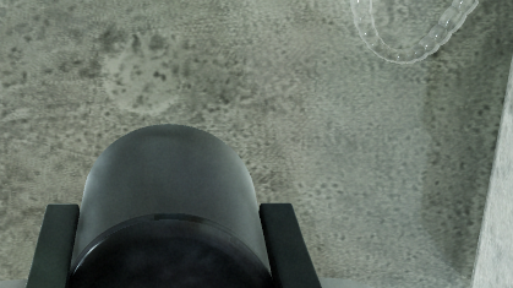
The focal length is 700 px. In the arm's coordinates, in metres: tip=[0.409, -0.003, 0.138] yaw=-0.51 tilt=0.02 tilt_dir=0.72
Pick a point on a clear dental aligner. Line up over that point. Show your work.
Clear dental aligner: at (445, 28)
Going straight down, the gripper lands at: (158, 33)
Error right in the picture: about 0.144 m
Error up in the picture: about 0.004 m
Picture right, in the arm's axes = (cos(yaw), sin(yaw)) = (cos(-0.51), sin(-0.51)) = (0.873, -0.488)
Picture up, in the arm's axes = (-sin(yaw), cos(yaw)) = (0.488, 0.873)
Move = error right * picture right + error up * picture up = 0.144 * (0.873, -0.488) + 0.004 * (0.488, 0.873) = (0.128, -0.067) m
New position = tip + move = (0.409, -0.003) + (0.128, -0.067) = (0.537, -0.070) m
Distance to move = sqrt(0.128^2 + (-0.067)^2) = 0.144 m
Already lined up (within 0.02 m)? 0.144 >= 0.02, so no
